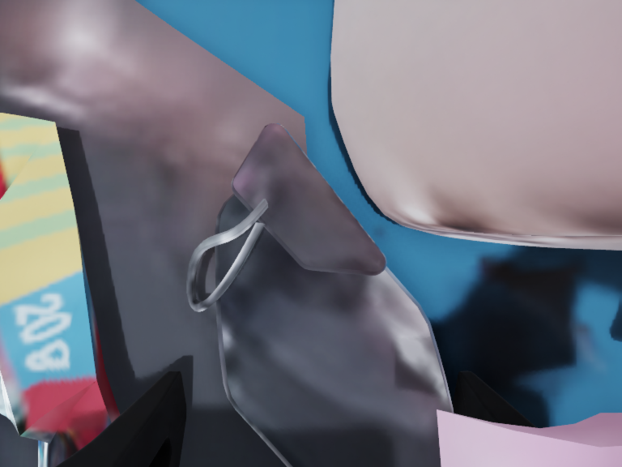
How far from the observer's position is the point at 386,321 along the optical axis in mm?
128

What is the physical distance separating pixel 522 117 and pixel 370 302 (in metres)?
0.071

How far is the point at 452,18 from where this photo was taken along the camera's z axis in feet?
0.213

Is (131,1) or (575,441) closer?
(575,441)

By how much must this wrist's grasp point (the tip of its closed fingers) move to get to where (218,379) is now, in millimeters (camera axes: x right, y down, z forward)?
(-26, 0, 10)

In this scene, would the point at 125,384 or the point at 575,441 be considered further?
the point at 125,384

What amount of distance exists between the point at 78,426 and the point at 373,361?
0.068 metres

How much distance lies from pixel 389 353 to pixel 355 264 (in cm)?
2.2

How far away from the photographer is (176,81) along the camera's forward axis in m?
0.155

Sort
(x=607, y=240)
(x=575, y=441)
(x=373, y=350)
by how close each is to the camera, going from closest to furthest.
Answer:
(x=575, y=441) < (x=607, y=240) < (x=373, y=350)

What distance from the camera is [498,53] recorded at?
2.43 inches

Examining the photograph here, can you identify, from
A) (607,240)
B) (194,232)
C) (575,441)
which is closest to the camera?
(575,441)

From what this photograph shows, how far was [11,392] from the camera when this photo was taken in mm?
123

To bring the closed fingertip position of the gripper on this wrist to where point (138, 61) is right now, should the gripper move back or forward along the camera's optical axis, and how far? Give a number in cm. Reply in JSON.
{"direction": "forward", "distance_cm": 2.6}

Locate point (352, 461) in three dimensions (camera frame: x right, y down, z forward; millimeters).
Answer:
(9, 52, 123)

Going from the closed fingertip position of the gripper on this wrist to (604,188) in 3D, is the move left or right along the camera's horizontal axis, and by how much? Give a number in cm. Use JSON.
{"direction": "right", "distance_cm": 3.1}

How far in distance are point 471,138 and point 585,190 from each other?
0.017 meters

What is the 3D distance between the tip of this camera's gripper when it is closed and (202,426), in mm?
33

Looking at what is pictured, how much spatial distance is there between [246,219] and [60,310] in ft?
0.158

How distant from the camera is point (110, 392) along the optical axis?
0.446ft

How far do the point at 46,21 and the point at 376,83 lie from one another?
11.8 cm

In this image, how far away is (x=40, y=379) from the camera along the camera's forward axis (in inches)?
4.88

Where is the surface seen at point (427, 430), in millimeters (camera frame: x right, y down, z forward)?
(27, 45, 125)

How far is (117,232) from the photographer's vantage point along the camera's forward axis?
14.7cm

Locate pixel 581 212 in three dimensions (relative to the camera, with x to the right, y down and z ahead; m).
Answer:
(0.033, -0.003, 0.067)

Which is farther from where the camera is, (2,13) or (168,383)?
(2,13)

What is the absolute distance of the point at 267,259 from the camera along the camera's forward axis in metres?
0.127
